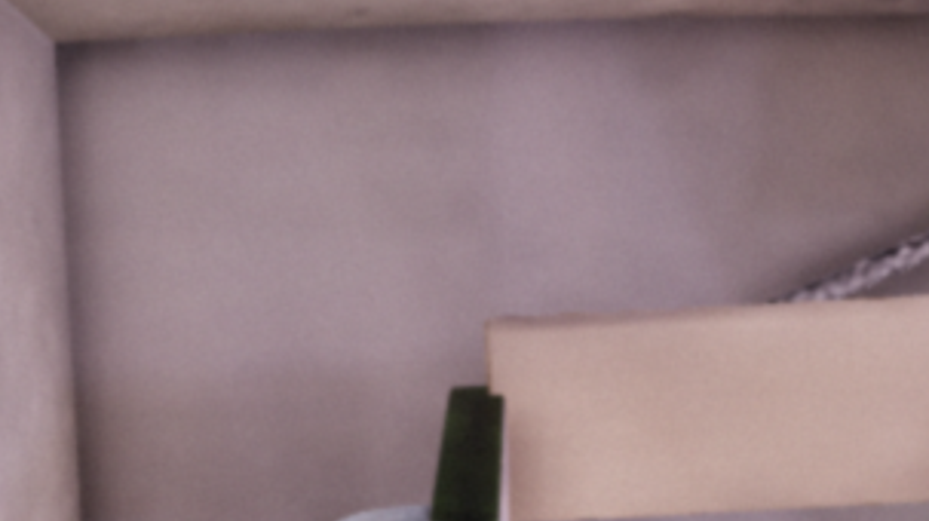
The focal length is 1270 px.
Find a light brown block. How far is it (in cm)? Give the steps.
Pixel: (709, 418)
Opposite edges: (791, 303), (801, 508)
Size in pixels = sqrt((801 - 791)**2 + (508 - 303)**2) = 205 px
Actual size ~ 2.5 cm
Distance = focal length * actual size / size in pixels = 1270 * 2.5 / 205 = 15.5 cm
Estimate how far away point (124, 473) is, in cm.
23.9
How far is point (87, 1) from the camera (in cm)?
21.3
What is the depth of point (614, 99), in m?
0.240
